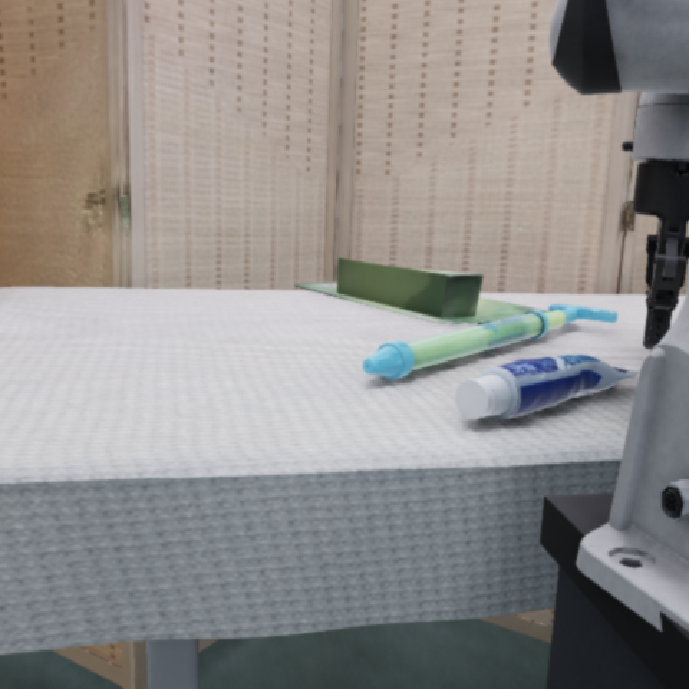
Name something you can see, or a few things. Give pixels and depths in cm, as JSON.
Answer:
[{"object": "green blister package", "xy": [455, 307], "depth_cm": 97.0}]

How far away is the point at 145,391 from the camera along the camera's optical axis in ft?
1.989

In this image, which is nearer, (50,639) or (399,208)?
(50,639)

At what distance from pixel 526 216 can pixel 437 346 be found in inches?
31.44

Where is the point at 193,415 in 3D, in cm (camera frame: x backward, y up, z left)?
(-54.8, -4.7, 9.9)

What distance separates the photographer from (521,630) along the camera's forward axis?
1542 millimetres

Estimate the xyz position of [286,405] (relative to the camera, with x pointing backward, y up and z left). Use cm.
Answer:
(-58.0, -4.3, 4.0)

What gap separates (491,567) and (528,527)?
0.110 feet

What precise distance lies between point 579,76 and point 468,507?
0.376 meters

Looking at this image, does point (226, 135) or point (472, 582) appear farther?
point (226, 135)

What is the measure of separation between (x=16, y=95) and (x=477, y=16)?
0.756m

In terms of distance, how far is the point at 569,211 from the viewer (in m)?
1.383

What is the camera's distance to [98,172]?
1.222 metres

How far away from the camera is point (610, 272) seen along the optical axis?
4.435 ft

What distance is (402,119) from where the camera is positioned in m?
1.545

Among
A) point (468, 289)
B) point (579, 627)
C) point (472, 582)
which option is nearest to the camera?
point (579, 627)

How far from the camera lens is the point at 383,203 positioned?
159.3 centimetres

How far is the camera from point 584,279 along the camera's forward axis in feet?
4.537
